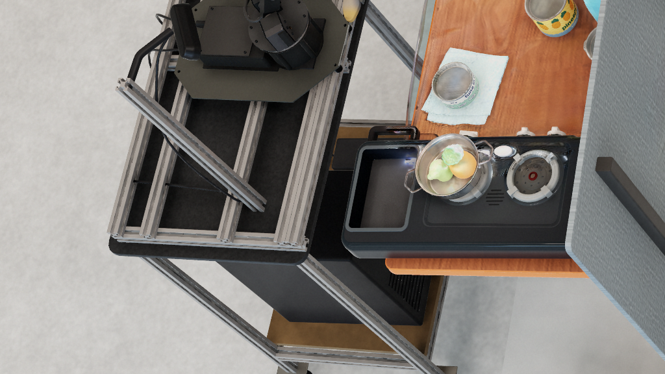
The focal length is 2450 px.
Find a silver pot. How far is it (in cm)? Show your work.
Position in the image: (439, 143)
Edge pixels: (441, 198), (456, 133)
Apparent size = sqrt((456 - 441)**2 + (198 - 133)**2) = 67 px
Actual size ~ 10.3 cm
Distance = focal length * actual size / apparent size = 2450 * 10.3 / 67 = 376.6 cm
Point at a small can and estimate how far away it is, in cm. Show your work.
Position in the image: (458, 86)
Edge pixels: (439, 68), (472, 101)
Apparent size = sqrt((472 - 439)**2 + (101 - 68)**2) = 47 px
Actual size ~ 7.2 cm
Distance = focal length * actual size / apparent size = 2450 * 7.2 / 47 = 375.3 cm
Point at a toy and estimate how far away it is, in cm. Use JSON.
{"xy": [460, 162], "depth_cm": 354.0}
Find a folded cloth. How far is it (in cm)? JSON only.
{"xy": [493, 76], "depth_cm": 367.6}
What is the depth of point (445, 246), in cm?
354.8
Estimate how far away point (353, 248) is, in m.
3.619
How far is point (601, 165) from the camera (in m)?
3.224
